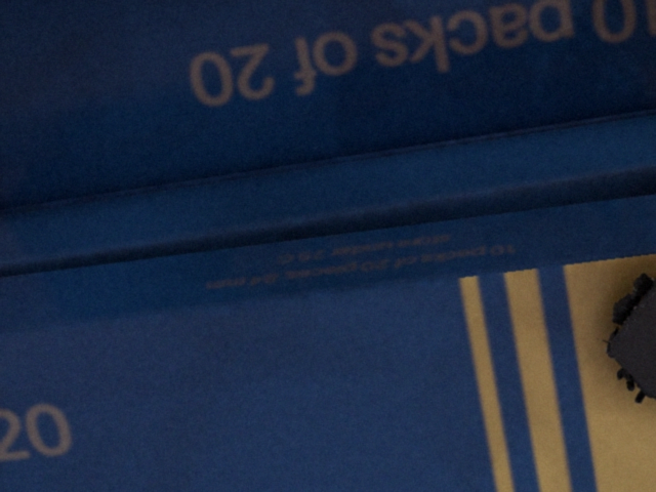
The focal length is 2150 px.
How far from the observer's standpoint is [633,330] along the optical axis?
418 mm

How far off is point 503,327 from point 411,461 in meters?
0.038

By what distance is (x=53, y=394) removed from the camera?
0.453 metres

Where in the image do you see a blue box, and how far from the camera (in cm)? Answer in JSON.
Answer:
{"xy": [221, 179], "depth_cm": 49.4}

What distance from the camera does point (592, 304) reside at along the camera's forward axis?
1.419 feet

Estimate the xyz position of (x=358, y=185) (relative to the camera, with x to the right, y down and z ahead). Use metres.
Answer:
(0.007, -0.014, 0.479)

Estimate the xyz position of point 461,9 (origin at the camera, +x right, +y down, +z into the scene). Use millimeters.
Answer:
(30, -52, 474)

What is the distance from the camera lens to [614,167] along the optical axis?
1.519ft

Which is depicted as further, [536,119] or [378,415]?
[536,119]

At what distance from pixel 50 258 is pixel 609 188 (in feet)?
0.406

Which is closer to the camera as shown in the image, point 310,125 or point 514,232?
point 514,232

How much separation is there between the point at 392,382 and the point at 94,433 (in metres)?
0.065

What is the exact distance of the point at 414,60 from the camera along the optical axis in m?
0.480

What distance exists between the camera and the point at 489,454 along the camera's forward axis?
0.451 m

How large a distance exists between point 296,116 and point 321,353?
0.224ft

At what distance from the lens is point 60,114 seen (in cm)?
48.9

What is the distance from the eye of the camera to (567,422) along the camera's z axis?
1.464 ft
